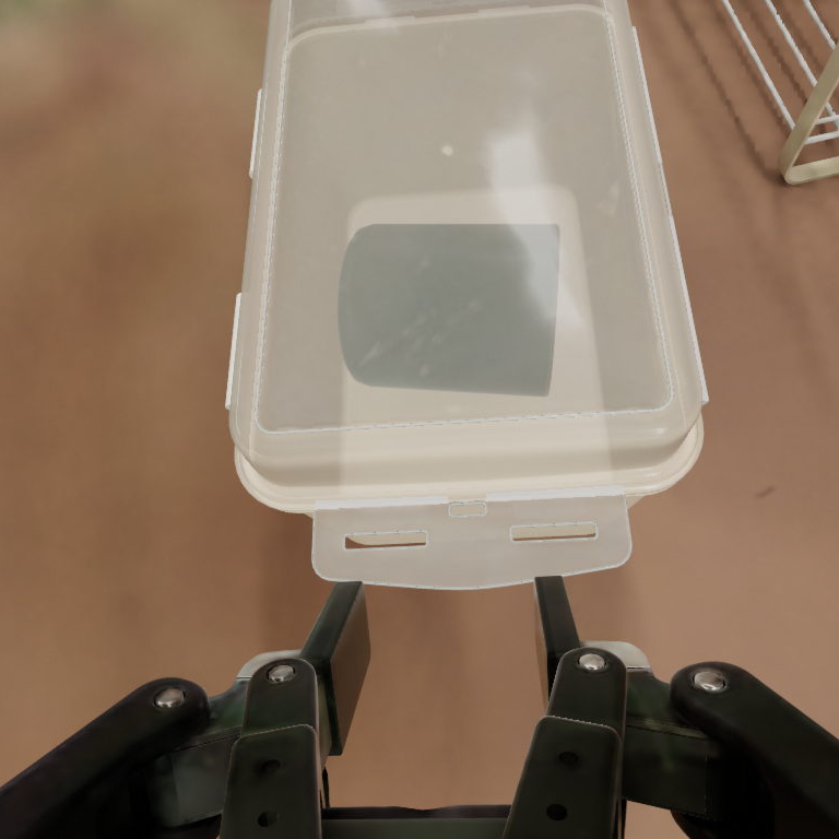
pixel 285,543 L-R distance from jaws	left 3 inches
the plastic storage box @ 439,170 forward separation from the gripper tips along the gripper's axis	3 inches
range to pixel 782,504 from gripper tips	8 inches
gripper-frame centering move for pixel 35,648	left 8 inches, down 3 inches
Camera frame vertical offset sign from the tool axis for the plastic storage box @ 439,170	up
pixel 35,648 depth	12 inches
